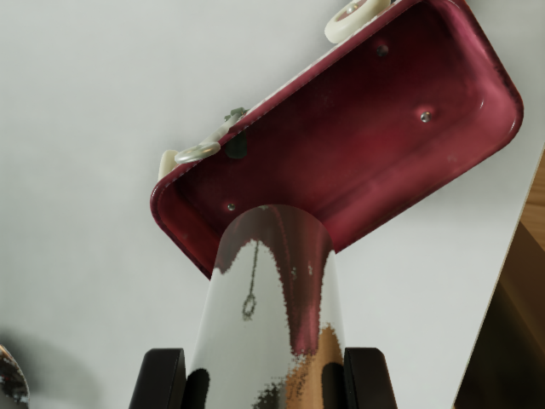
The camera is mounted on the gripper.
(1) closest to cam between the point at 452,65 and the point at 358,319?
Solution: point at 452,65
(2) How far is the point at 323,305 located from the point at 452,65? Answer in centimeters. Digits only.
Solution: 8.8
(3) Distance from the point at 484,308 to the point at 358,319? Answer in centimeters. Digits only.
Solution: 5.1
